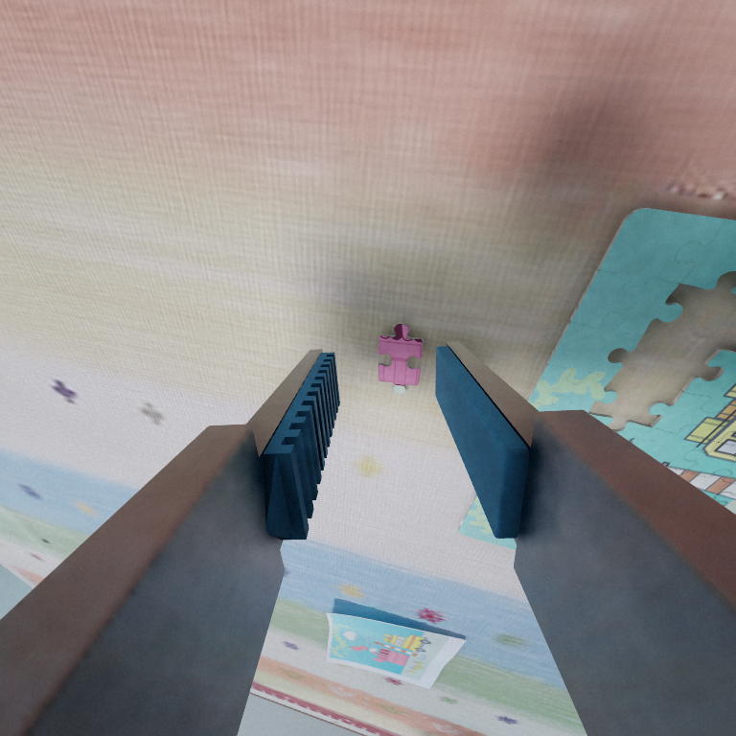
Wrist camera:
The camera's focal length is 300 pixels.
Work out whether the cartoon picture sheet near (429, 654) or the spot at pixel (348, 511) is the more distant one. The cartoon picture sheet near (429, 654)
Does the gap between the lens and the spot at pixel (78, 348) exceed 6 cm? Yes
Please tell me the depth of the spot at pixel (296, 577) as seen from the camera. 23.8 cm
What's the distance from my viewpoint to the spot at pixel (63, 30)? 8.0 cm
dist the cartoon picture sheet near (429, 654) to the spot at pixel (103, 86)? 39.0 cm
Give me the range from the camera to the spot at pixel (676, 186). 6.9 cm
